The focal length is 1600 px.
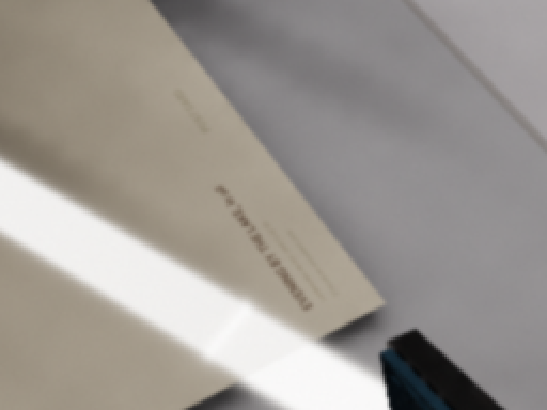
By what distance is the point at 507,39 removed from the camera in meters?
0.494

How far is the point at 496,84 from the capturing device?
0.483 metres

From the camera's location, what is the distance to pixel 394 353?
0.270 metres

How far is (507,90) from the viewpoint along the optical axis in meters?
0.481
